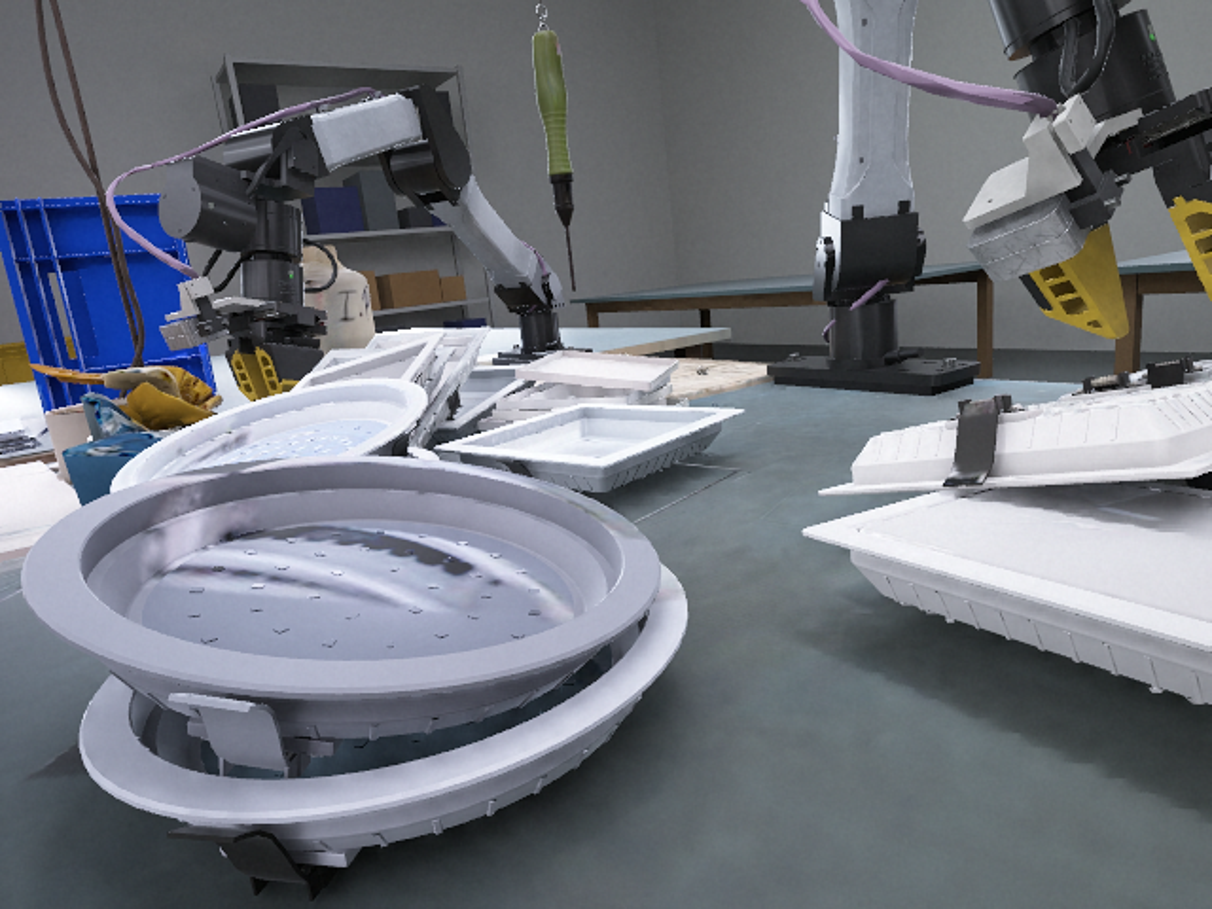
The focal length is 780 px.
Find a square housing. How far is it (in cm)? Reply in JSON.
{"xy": [623, 455], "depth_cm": 42.6}
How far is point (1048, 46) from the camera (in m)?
0.37
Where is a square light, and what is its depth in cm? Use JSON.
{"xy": [1180, 425], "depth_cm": 26.3}
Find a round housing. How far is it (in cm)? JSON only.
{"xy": [313, 588], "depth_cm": 23.8}
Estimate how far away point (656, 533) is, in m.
0.40
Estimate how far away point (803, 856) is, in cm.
17.6
